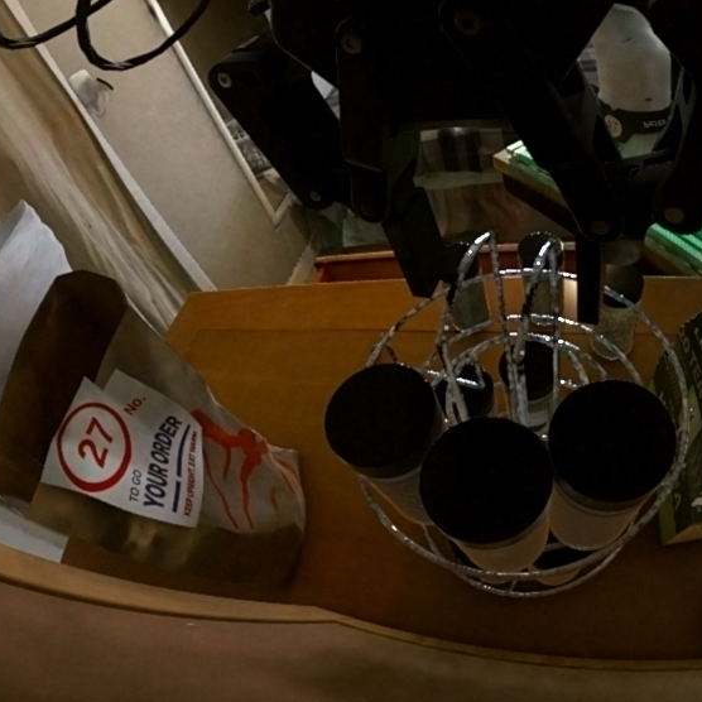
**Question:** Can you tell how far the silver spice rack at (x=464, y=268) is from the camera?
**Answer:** 15.0cm

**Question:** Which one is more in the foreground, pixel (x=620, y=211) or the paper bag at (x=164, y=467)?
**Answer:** pixel (x=620, y=211)

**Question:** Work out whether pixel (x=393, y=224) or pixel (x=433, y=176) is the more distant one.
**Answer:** pixel (x=433, y=176)

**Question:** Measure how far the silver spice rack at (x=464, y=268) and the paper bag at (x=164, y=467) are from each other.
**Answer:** 18.2cm

